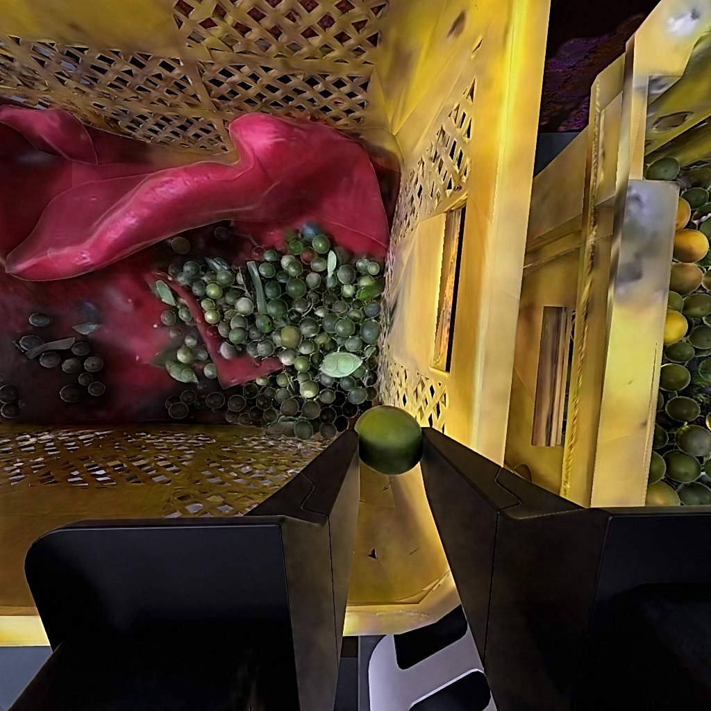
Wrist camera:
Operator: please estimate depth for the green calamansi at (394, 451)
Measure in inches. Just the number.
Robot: 4
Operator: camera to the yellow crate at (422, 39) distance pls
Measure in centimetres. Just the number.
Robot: 21
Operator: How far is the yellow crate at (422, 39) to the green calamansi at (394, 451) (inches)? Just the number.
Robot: 10
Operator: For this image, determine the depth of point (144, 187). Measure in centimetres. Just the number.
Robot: 25
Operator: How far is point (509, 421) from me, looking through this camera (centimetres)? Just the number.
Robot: 30
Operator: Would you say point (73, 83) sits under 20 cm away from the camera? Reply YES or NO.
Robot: NO
